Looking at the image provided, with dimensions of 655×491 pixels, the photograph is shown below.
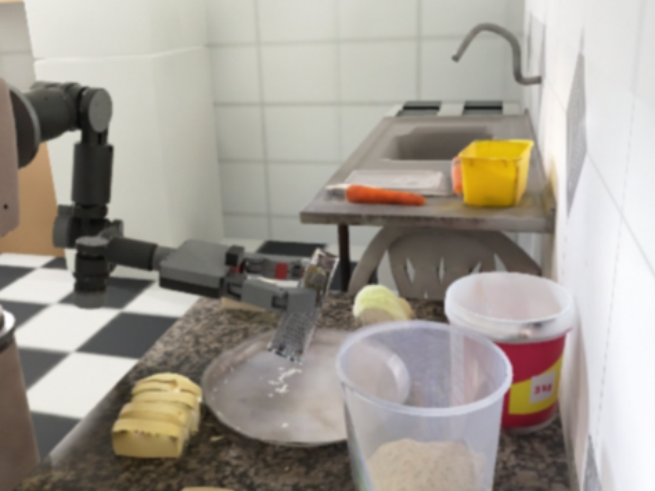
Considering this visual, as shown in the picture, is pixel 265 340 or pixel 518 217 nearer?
pixel 265 340

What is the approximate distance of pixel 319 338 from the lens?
1.262 meters

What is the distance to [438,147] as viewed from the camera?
7.194 feet

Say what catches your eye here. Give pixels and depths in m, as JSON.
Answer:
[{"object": "silver metal box grater", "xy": [287, 340], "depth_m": 1.123}, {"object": "tall clear plastic container", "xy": [405, 432], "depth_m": 0.733}, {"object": "yellow plastic bin", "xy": [500, 183], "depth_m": 1.398}]

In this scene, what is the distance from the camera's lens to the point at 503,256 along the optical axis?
1629mm

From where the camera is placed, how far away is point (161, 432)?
94.5 centimetres

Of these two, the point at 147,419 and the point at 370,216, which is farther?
the point at 370,216

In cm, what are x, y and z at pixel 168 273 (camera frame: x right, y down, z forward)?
(-26.3, 4.6, 107.5)

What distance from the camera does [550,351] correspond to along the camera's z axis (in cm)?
95.9

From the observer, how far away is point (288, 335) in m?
1.119

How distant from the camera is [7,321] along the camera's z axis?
1.126 meters

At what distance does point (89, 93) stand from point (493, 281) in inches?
33.70

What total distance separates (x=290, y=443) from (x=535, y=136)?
1335 millimetres

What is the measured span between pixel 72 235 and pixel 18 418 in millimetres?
386

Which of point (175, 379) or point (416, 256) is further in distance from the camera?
point (416, 256)

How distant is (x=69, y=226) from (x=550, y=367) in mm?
959

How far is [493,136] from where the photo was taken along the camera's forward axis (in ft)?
6.958

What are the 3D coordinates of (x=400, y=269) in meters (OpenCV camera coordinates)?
(0.186, 0.059, 1.701)
